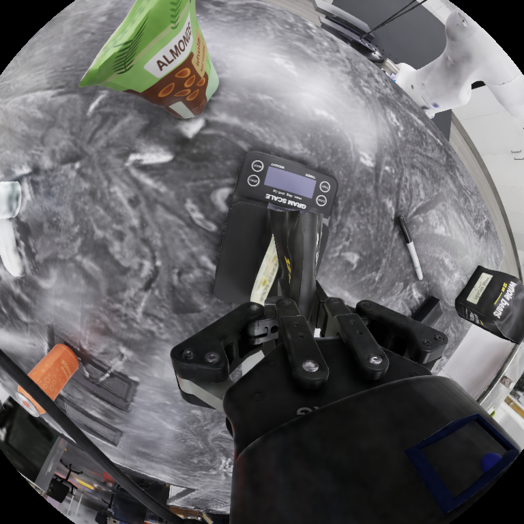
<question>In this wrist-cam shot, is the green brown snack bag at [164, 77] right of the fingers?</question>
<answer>no</answer>
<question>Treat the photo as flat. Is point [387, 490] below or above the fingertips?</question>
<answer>below</answer>
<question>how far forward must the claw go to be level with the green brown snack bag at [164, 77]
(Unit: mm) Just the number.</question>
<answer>18</answer>
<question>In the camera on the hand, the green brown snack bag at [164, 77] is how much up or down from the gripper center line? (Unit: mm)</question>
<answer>up 183</answer>
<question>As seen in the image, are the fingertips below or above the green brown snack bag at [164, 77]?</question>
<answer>below</answer>
